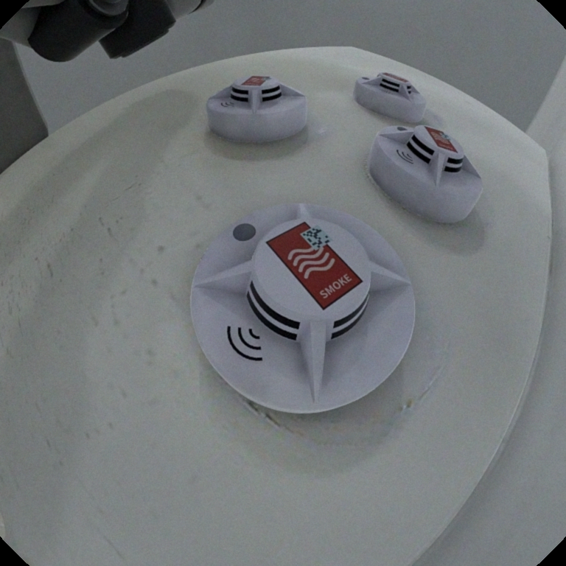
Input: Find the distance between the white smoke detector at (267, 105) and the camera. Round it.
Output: It's 19 centimetres away.
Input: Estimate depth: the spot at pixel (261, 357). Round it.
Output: About 9 centimetres from the camera.
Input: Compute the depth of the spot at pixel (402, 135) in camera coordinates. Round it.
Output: The depth is 16 centimetres.
